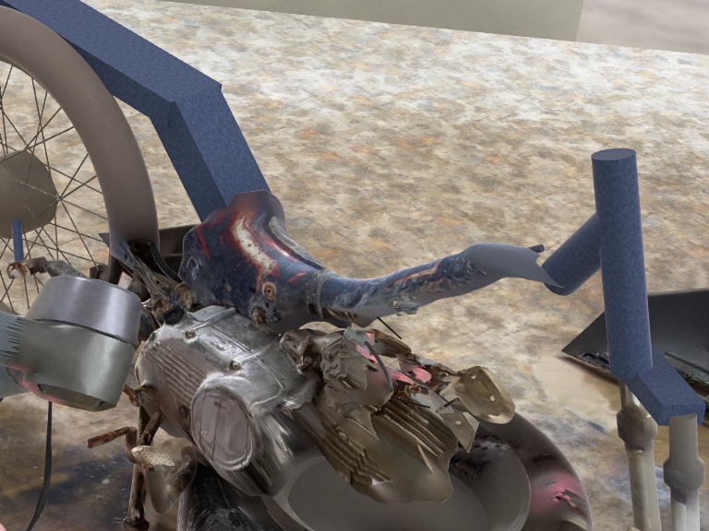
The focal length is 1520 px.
Question: Please report the distance between the lens and the motorcycle assembly near (229, 383).
Answer: around 1.88 m

Question: How far is point (693, 488) from me, looking through this camera?
Answer: around 1.63 m

Question: what's the real distance the motorcycle assembly near (229, 383) to point (153, 411)
Answer: around 0.19 m

Question: How far is point (243, 395) away from point (175, 326)?
Answer: around 0.15 m

Question: depth from camera for point (243, 395)
Answer: around 1.87 m

Question: Would point (153, 411) be more than 0.86 m from the camera in this shot?
Answer: yes

Question: What's the z-distance of point (160, 378) from the camera?
Answer: around 1.99 m

Question: How far is point (148, 387) from where the picture was taken?
Answer: around 1.99 m

